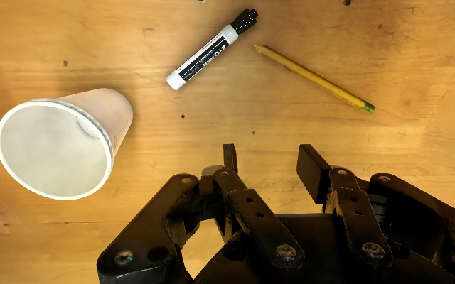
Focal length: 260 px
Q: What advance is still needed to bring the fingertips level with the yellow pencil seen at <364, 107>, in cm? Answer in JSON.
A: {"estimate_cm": 15.5}
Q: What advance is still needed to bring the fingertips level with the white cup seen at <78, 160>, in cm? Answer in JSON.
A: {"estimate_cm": 9.6}
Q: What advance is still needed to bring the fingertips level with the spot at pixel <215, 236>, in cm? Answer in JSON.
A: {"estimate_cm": 16.1}
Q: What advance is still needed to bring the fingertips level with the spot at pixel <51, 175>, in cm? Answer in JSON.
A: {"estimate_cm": 6.3}
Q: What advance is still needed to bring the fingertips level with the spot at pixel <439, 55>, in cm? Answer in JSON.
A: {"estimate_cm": 15.8}
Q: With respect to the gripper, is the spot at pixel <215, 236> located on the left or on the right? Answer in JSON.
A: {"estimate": "left"}
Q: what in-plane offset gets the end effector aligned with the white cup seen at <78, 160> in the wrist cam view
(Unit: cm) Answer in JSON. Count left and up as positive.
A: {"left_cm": 17.8, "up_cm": -4.9}
